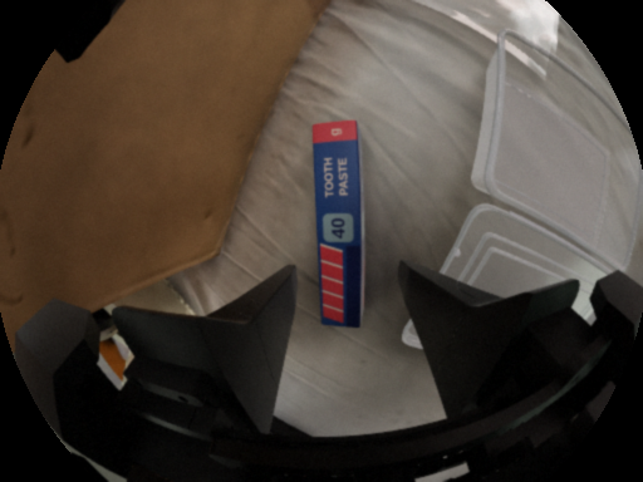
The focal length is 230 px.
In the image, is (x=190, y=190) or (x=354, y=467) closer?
(x=354, y=467)

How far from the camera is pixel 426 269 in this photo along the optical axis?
3.43 inches

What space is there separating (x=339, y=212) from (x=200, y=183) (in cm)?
8.1

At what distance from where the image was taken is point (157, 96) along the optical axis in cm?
6.1

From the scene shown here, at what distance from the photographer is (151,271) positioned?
10.3 centimetres

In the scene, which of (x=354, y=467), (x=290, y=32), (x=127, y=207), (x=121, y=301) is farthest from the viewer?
(x=121, y=301)

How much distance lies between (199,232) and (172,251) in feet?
0.076

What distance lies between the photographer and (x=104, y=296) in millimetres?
73

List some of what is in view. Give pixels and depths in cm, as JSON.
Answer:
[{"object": "clear plastic container", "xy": [554, 173], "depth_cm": 9.1}]

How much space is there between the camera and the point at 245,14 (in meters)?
0.064

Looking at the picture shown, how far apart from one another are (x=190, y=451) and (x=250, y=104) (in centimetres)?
15.5

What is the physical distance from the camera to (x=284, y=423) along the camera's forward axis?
0.199 meters

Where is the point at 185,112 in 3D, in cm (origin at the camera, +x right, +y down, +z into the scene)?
(-6.2, -5.9, 7.9)

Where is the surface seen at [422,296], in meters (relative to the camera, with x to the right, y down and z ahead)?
(0.039, 0.022, 0.080)

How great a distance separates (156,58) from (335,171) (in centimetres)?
9.9

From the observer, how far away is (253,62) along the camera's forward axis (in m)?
0.094

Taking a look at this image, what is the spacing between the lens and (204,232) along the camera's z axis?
0.138 m

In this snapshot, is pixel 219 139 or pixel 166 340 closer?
pixel 166 340
